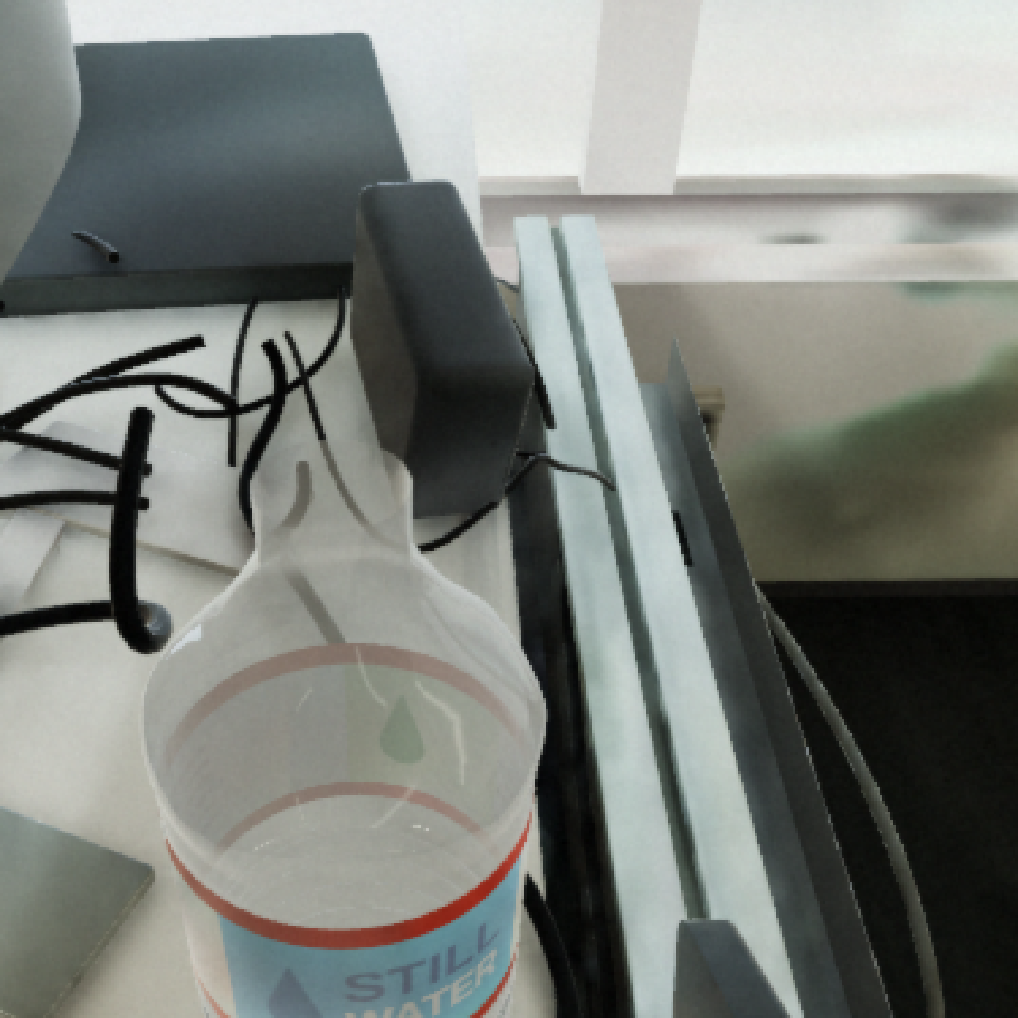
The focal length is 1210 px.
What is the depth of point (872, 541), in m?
1.57
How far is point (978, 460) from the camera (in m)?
1.48
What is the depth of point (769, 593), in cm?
159.6
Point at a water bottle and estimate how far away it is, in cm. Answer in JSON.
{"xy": [394, 758], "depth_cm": 17.3}
